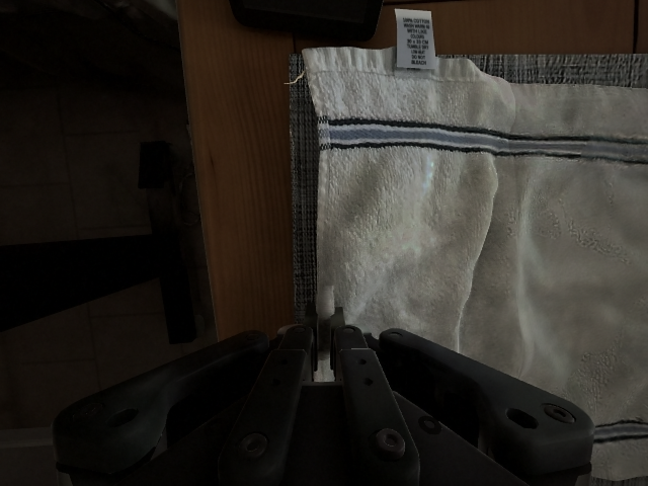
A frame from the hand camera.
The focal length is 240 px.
farther one between the point at [439, 290] and the point at [51, 411]: point at [51, 411]
depth order the point at [429, 224] vs the point at [50, 484] - farther: point at [50, 484]
d(the point at [51, 411], the point at [439, 290]) (inches): 54.0
camera depth of the point at [198, 261] (inches): 32.2
farther from viewpoint the point at [575, 98] vs the point at [176, 60]: point at [176, 60]
the point at [429, 224] ↔ the point at [575, 98] distance (inches): 5.9
